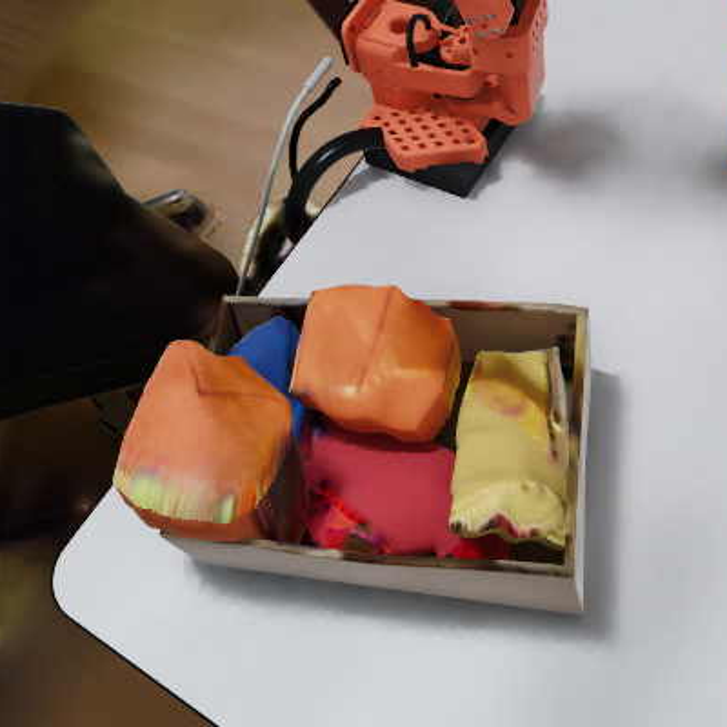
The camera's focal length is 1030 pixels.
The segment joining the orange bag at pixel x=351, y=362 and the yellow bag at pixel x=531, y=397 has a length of 9.8 cm.
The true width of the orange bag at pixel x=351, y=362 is 9.4 cm.
